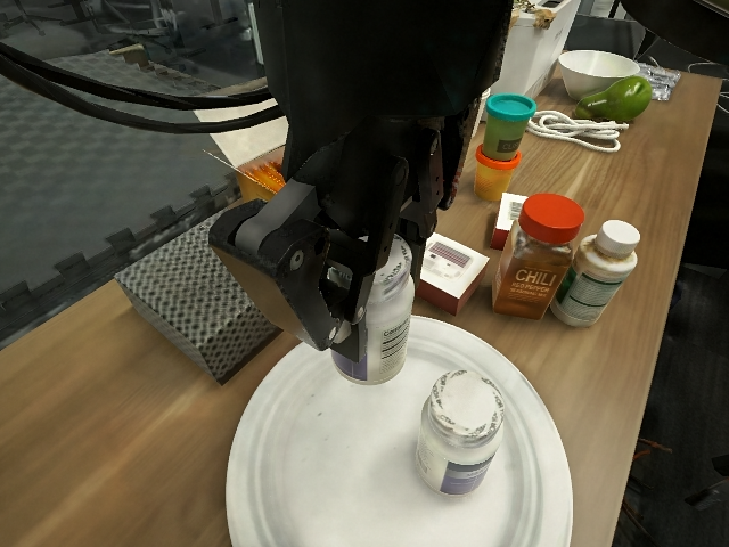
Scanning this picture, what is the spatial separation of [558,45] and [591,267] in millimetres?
512

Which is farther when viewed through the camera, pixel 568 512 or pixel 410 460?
pixel 410 460

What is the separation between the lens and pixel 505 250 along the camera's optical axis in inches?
13.63

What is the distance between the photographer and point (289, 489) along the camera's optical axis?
264 mm

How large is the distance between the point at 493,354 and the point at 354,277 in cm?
19.9

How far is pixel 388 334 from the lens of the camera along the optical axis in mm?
198

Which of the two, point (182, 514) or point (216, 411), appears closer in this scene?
point (182, 514)

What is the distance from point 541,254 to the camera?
304 mm

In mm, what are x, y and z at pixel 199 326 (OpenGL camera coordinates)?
(-116, -37, -282)

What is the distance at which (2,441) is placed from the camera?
0.289 metres

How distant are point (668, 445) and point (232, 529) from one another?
1.581 meters

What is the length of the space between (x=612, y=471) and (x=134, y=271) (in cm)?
37.8

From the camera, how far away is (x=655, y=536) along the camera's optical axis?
3.743 ft

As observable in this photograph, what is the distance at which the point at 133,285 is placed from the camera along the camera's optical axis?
309 mm

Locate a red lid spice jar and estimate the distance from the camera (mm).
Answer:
(537,285), 328 mm

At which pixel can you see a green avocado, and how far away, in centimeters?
(621, 103), 59.8 centimeters

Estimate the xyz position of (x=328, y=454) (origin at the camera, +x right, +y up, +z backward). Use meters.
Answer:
(-0.025, -0.125, -0.278)

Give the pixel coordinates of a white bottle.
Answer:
(463,476)

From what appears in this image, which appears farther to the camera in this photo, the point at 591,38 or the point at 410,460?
the point at 591,38

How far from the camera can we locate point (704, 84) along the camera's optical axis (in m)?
0.724
